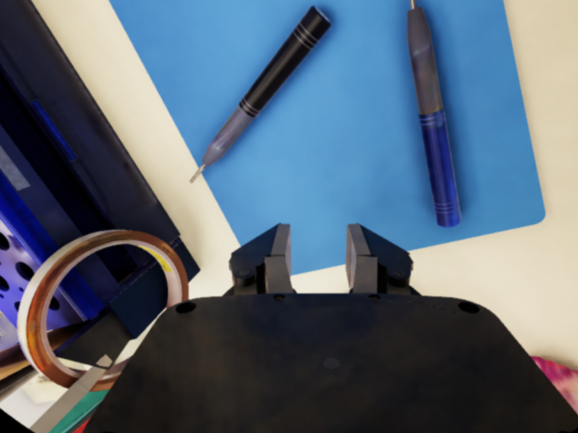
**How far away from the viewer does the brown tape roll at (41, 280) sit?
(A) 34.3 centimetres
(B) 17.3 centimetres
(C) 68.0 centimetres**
(B) 17.3 centimetres

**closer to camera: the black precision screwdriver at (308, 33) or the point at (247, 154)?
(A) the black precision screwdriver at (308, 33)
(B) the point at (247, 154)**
(A) the black precision screwdriver at (308, 33)

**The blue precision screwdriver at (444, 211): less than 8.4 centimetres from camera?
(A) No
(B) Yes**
(A) No

